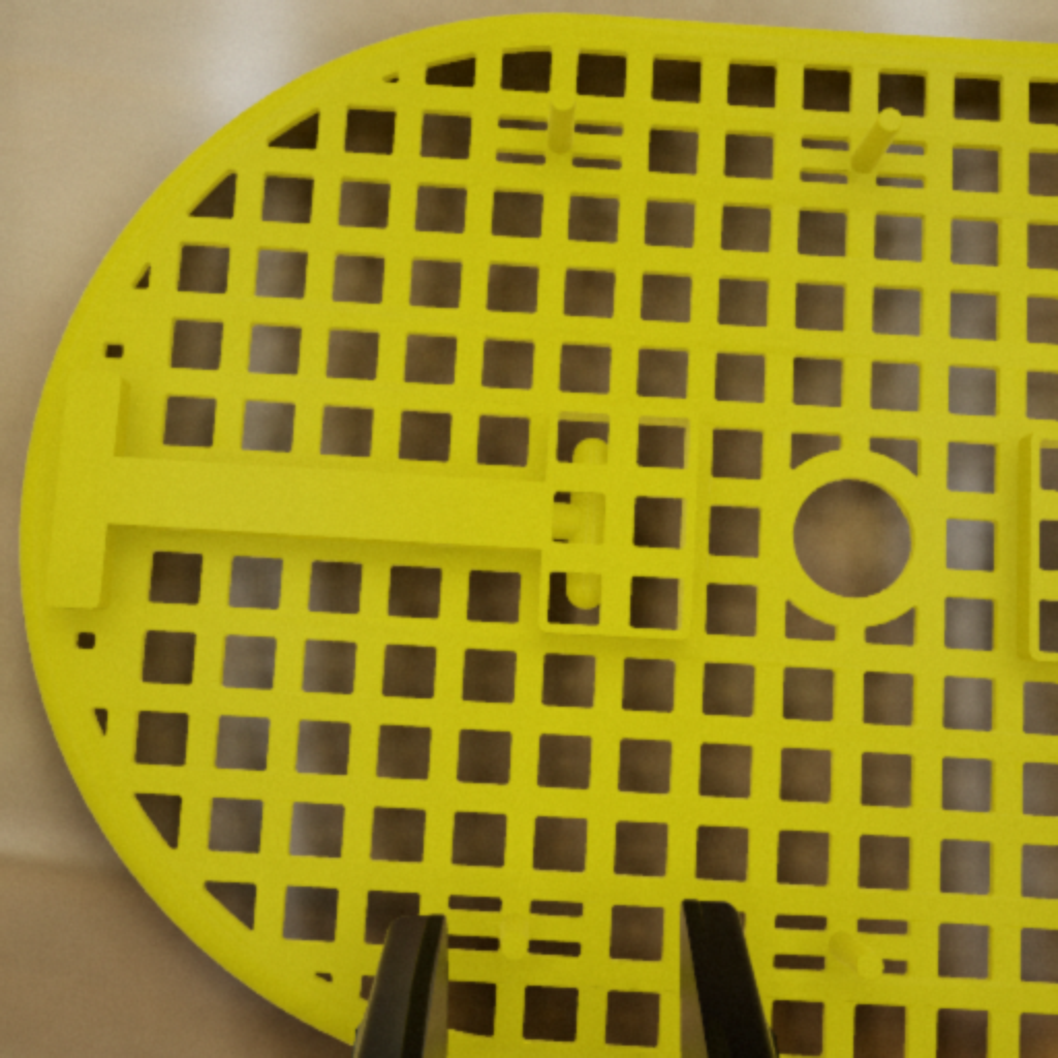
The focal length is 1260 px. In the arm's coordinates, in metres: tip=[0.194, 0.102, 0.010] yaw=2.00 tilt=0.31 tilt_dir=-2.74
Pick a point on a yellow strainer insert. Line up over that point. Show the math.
Yellow strainer insert: at (397, 511)
Spot straight below the gripper: (553, 930)
Gap right in the image ~ -0.021 m
Gap up in the image ~ 0.058 m
Image right, in the arm's axes = (cos(yaw), sin(yaw)) = (cos(2.00), sin(2.00)) = (-0.416, 0.909)
Image up, in the arm's axes = (-sin(yaw), cos(yaw)) = (-0.909, -0.416)
Move = gap right * image right + gap up * image up = -0.021 * (-0.416, 0.909) + 0.058 * (-0.909, -0.416) = (-0.044, -0.043) m
New position = tip + move = (0.194, 0.102) + (-0.044, -0.043) = (0.150, 0.059) m
Distance to move = sqrt((-0.044)**2 + (-0.043)**2) = 0.062 m
Lined up before moving (within 0.02 m)? 0.062 >= 0.02, so no
